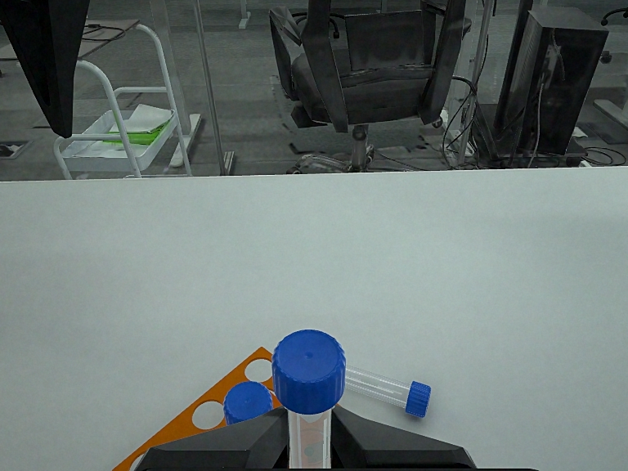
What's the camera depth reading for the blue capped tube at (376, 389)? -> 0.30 m
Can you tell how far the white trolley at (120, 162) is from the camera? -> 1.36 m
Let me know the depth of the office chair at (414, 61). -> 1.25 m
